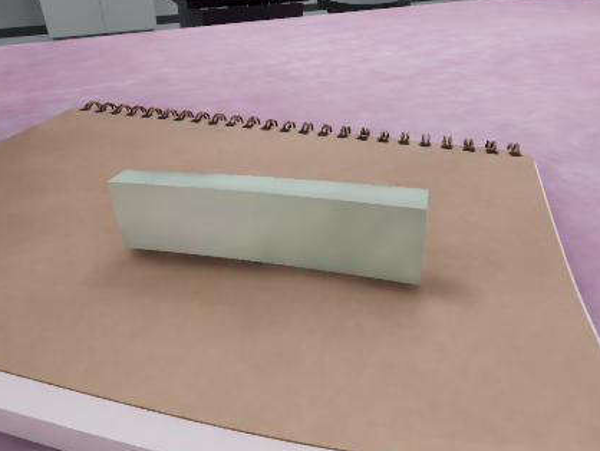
Length of the straight line joining pixel [481, 443] and the pale green bar at [141, 201]? 0.088 m
At what distance from the camera does pixel [540, 362] appear? 0.086 m
Tell me the distance between the camera and pixel [474, 445]. 0.072 m
What distance is pixel [267, 108] from the camera at? 0.253 m
Need depth of pixel [157, 33] from the camera. 0.432 m
Find the real distance, not the image one, between pixel [157, 33] and pixel [540, 362]. 0.440 m
